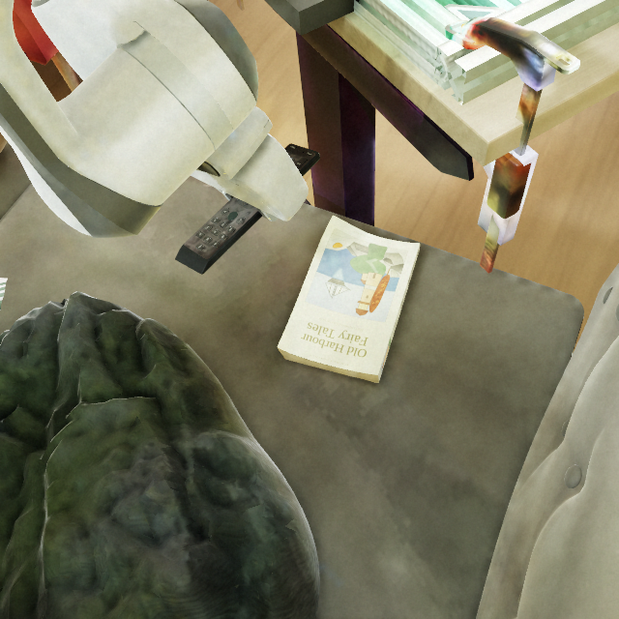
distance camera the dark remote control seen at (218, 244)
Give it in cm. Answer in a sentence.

The dark remote control seen at (218, 244) lies at roughly 66.6 centimeters from the camera.

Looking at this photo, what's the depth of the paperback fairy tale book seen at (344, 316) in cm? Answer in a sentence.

The estimated depth of the paperback fairy tale book seen at (344, 316) from the camera is 80.2 centimeters.

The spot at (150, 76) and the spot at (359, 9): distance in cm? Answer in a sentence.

A straight line from the spot at (150, 76) to the spot at (359, 9) would be 28.7 centimeters long.

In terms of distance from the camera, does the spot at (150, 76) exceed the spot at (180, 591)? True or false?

False.

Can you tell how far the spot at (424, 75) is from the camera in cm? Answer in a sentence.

From the viewpoint of this photo, the spot at (424, 75) is 58.9 centimeters away.

